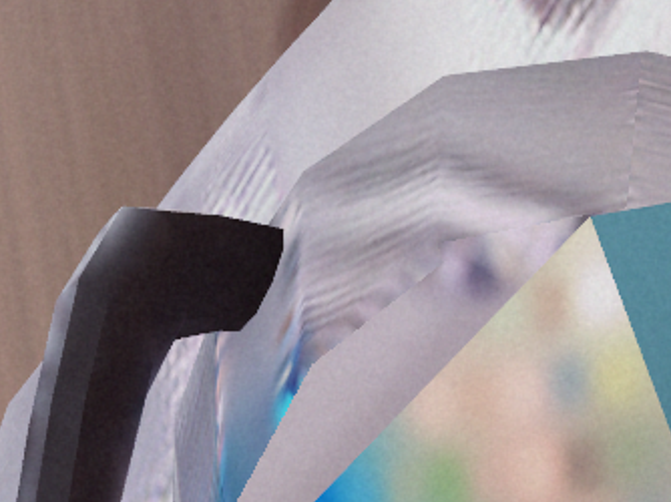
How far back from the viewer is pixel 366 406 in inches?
13.16

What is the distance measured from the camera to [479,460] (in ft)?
1.05

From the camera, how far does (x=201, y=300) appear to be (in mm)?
340

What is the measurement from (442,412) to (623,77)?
34 mm

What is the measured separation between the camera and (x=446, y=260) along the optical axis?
0.33 m

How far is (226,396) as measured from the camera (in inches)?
13.64

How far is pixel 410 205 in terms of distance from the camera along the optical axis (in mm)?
334

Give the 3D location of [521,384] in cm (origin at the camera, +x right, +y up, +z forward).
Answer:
(1.3, -1.0, 31.7)

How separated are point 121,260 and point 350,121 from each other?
192mm

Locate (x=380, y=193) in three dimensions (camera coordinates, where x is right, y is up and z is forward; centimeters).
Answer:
(0.3, 0.4, 33.9)

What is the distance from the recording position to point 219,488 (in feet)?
1.13

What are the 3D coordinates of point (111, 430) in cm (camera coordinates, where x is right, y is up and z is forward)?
(-1.6, -1.3, 31.7)

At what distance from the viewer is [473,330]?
1.085ft

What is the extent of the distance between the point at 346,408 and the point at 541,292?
1.01 inches

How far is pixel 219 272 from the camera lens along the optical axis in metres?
0.34
